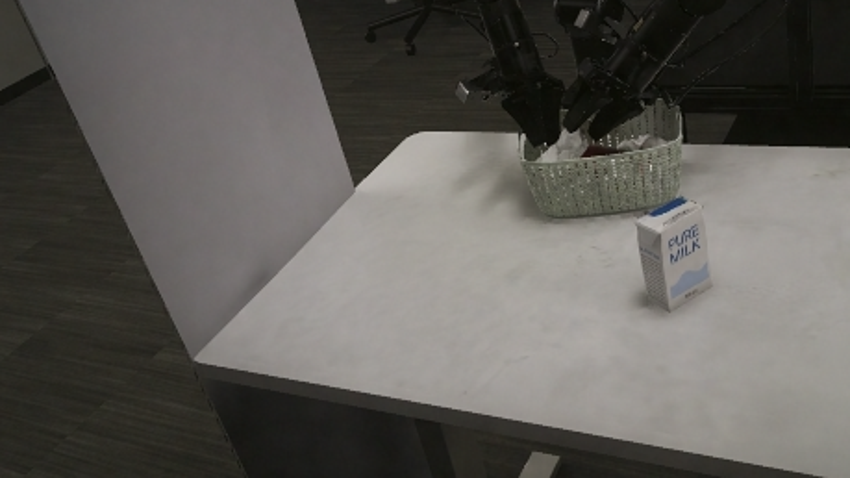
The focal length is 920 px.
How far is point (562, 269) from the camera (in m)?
1.122
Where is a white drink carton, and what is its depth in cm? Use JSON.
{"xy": [678, 238], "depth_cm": 97.2}
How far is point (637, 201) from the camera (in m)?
1.179
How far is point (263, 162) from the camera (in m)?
1.225
